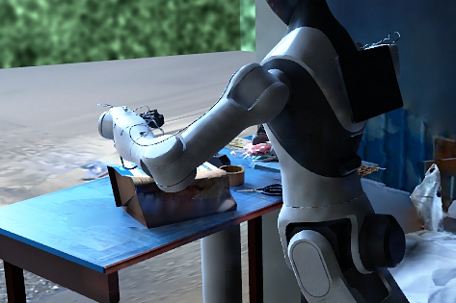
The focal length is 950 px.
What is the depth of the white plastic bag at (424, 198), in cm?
332.5
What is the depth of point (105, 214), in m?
2.811
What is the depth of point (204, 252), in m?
3.731
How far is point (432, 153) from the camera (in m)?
3.537
